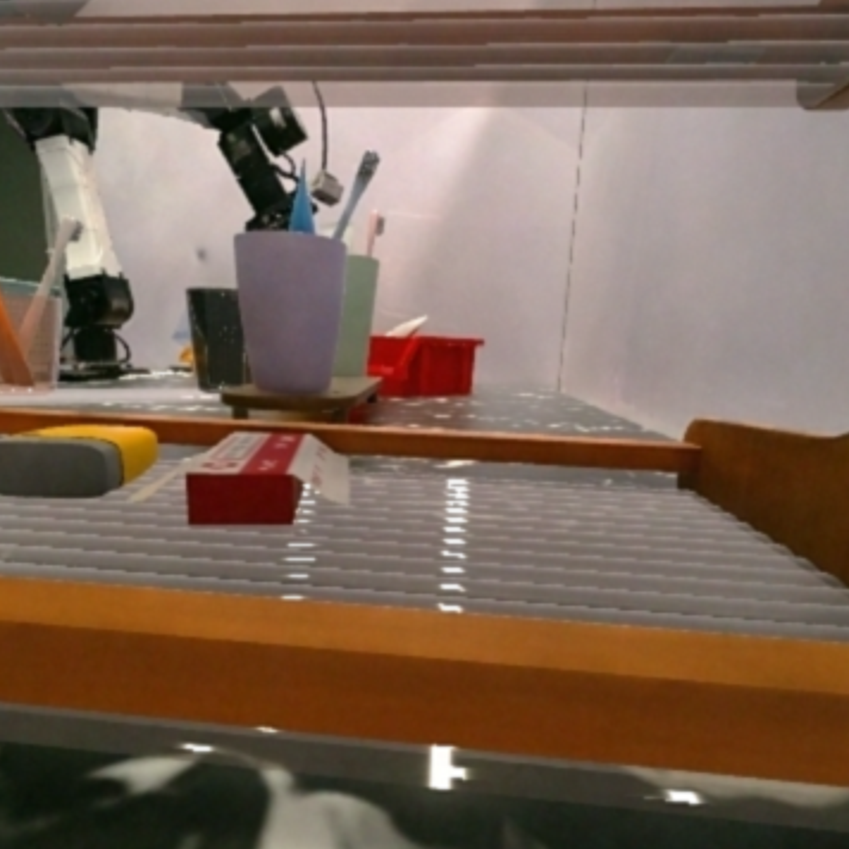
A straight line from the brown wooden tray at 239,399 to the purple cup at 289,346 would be 0.049 m long.
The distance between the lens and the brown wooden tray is 0.360 m.
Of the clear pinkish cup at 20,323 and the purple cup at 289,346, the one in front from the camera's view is the purple cup.
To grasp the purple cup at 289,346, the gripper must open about 0.070 m.
